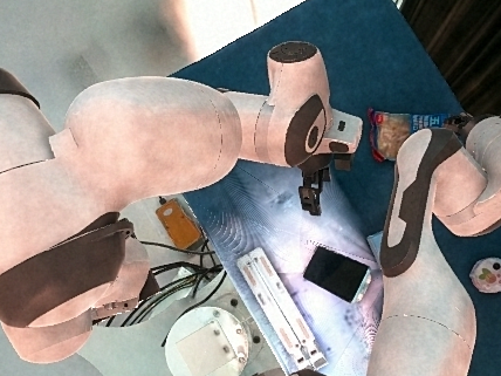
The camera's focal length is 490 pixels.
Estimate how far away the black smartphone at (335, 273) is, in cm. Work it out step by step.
Physical span ≈ 7.4 cm
Edges: (327, 290), (345, 256)
Span in the image = √((345 - 327)² + (290 - 256)²) = 38 px
Depth = focal length × physical span / span in the image = 490 × 7.4 / 38 = 95.4 cm
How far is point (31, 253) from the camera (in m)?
0.35
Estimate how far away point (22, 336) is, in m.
0.62
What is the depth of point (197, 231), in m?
1.76
